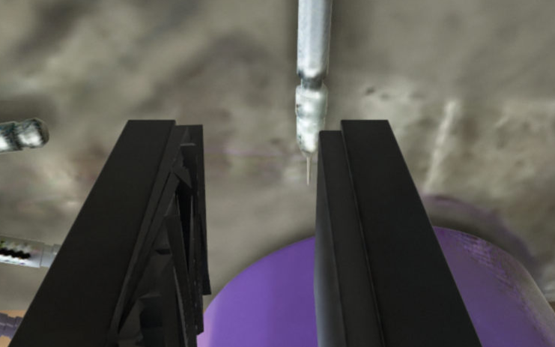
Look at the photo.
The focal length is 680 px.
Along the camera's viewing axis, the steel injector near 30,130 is 163mm out.
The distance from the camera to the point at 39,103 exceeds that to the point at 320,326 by 86mm.
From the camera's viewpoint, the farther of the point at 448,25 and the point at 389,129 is the point at 448,25.
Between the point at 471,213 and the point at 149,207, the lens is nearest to the point at 149,207.
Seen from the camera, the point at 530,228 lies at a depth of 220mm.
